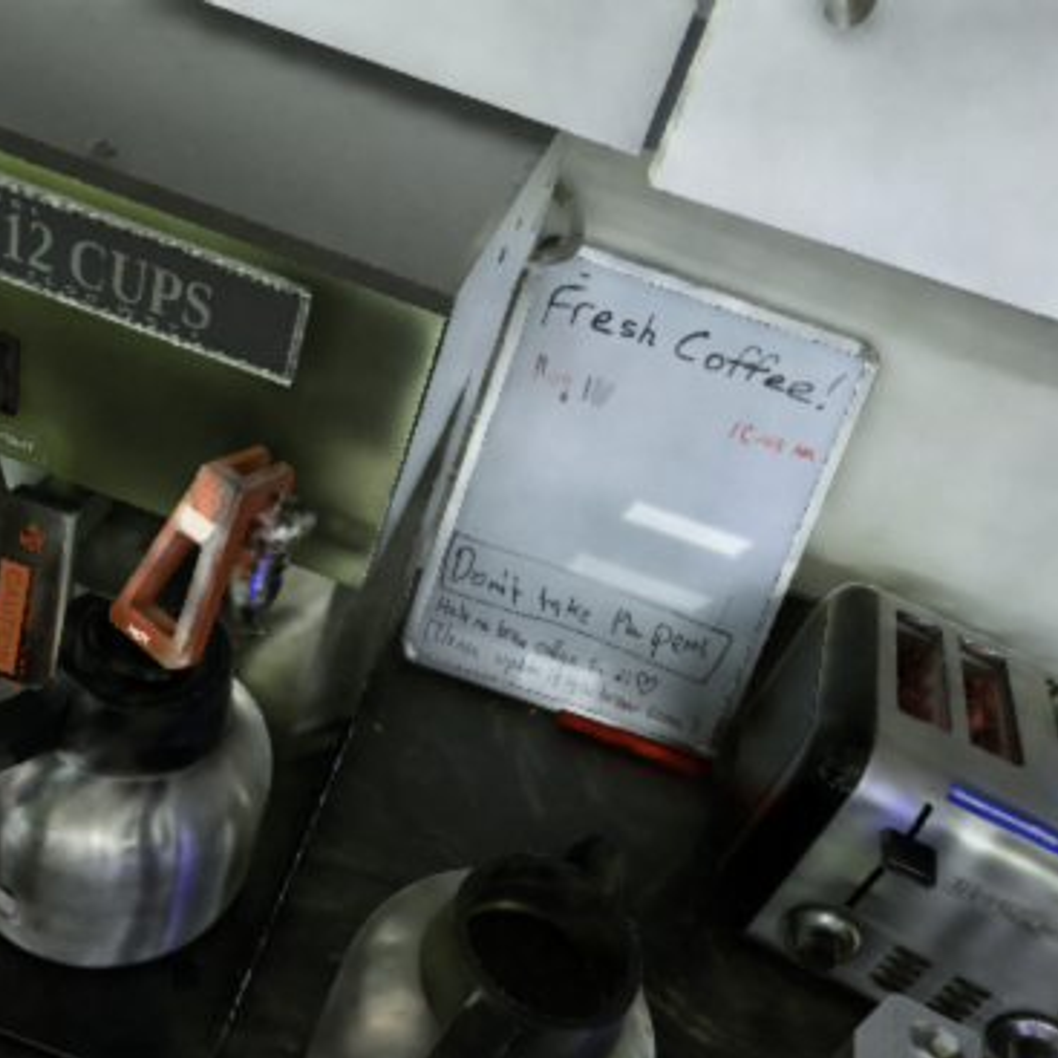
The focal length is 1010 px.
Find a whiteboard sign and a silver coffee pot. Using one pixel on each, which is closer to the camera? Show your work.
Whiteboard sign: at (696, 500), depth ~ 79.6 cm
Silver coffee pot: at (180, 814), depth ~ 50.4 cm
Compare the depths: 50.4 < 79.6
Closer: silver coffee pot
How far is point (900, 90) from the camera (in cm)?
37.3
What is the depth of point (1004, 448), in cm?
80.1
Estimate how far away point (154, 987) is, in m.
0.55
